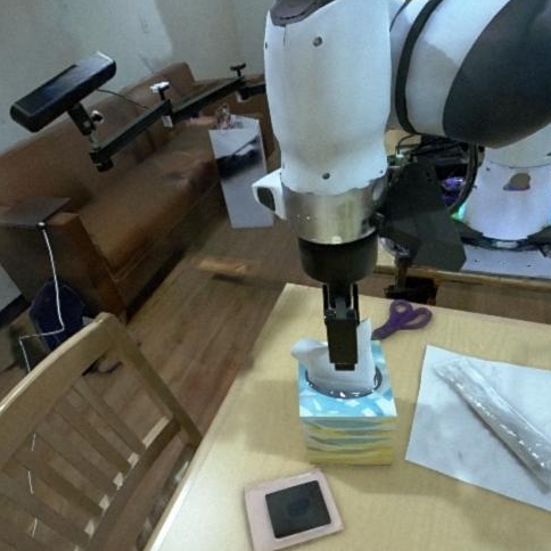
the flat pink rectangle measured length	11 cm
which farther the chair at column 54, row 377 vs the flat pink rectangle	the chair
